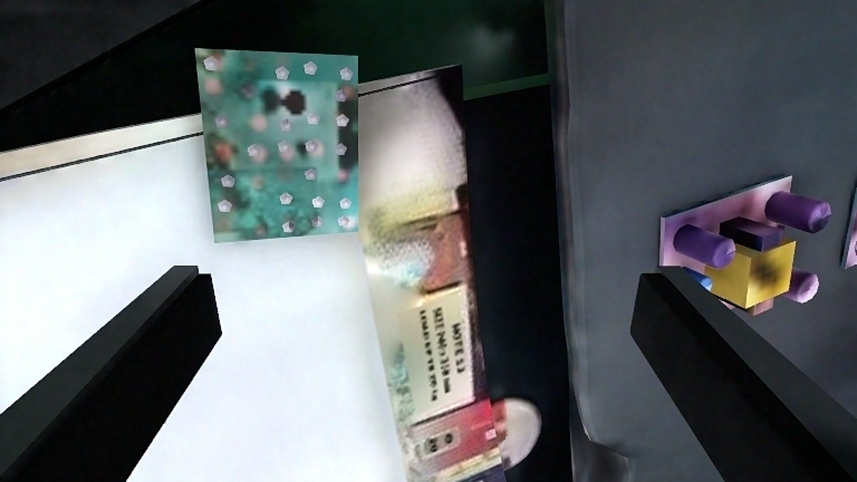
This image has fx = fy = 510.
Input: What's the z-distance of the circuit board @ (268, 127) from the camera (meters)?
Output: 0.142 meters
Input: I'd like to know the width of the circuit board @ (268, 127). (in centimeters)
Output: 4.2 centimeters
